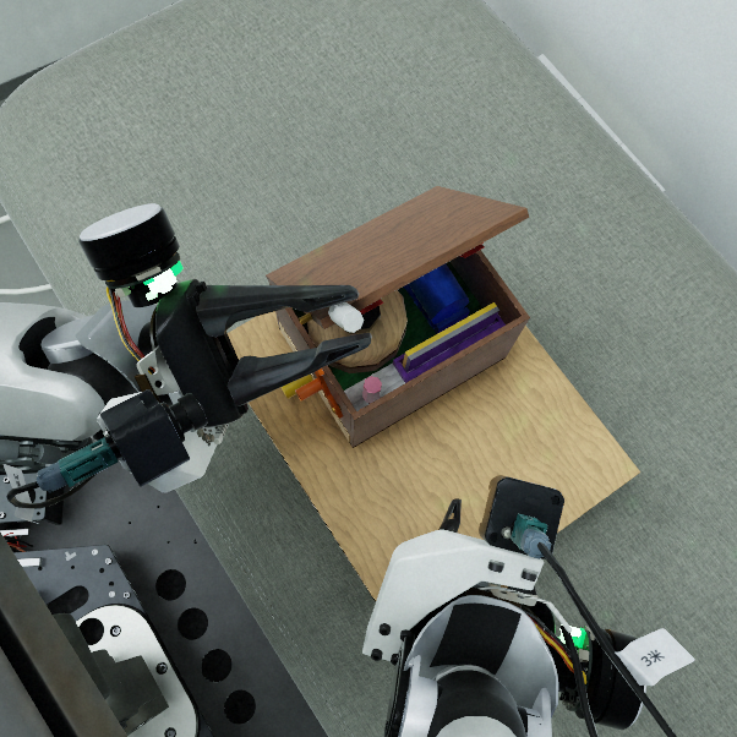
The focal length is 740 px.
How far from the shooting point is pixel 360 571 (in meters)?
0.492

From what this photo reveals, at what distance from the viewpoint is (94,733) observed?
229 mm

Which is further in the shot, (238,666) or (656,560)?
(238,666)

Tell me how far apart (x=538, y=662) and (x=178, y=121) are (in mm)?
591

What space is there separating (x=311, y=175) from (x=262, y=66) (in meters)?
0.141

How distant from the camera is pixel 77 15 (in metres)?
1.030

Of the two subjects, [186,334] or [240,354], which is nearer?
[186,334]

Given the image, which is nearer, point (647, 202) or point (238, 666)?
point (647, 202)

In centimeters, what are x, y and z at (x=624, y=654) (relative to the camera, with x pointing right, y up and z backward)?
(8.9, -9.9, -25.3)

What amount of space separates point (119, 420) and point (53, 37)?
93.3 centimetres

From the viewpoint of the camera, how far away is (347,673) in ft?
1.897

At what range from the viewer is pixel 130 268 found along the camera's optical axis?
0.352m

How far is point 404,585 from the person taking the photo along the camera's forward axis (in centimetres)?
33.2

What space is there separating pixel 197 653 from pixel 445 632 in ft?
1.845

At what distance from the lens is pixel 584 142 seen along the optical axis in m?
0.738

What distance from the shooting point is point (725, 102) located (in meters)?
0.792

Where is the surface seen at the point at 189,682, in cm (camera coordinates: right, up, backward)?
(-19.4, -34.1, -80.1)

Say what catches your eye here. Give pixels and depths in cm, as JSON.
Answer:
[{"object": "yellow rectangular block", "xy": [487, 317], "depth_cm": 48.5}]
